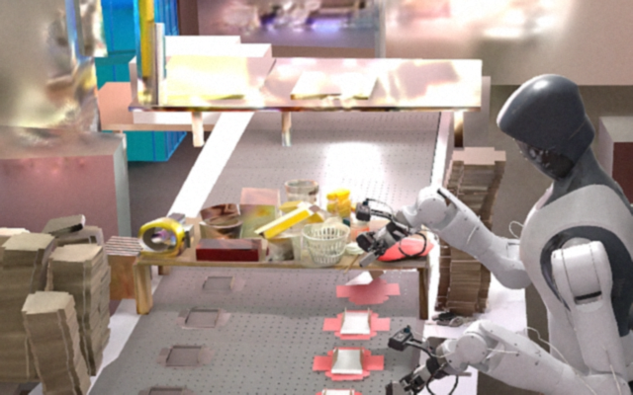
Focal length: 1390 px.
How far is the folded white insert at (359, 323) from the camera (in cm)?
404.4
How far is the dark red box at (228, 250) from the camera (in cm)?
402.5
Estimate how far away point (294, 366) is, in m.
3.81
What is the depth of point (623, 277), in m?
3.26
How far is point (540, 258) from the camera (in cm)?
326.1
